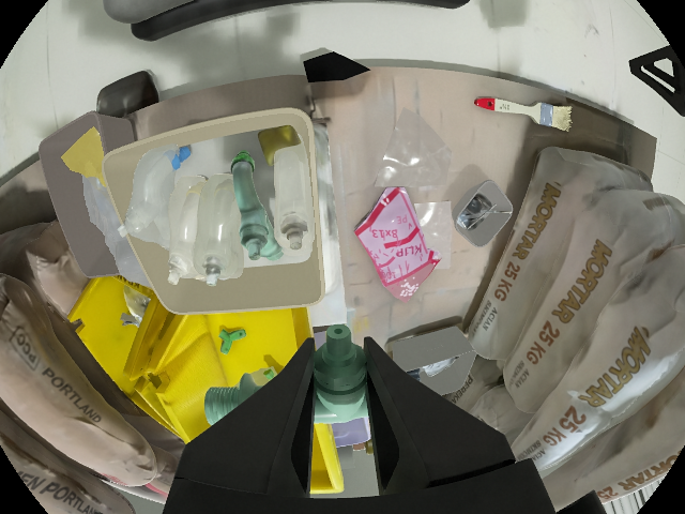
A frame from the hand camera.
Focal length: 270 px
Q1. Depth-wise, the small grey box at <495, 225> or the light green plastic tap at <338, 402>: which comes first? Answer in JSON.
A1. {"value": "light green plastic tap"}

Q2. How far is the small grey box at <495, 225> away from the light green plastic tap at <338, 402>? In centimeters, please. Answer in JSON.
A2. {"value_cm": 37.3}

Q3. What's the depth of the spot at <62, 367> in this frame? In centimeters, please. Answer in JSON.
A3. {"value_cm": 18.7}

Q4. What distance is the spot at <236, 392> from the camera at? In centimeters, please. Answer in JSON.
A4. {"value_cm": 10.4}

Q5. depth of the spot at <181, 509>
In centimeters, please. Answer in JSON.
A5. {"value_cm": 2.5}

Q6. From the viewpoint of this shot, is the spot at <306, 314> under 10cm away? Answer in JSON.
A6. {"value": false}

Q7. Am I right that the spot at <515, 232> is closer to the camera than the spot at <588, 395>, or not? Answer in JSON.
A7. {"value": false}

